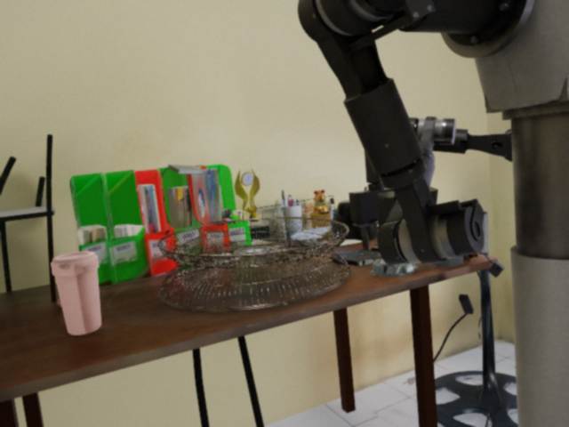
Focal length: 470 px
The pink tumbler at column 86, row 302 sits 95 cm from the camera.
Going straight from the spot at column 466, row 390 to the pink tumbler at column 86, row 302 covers 159 cm.
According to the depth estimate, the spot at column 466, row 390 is 193 cm from the camera.
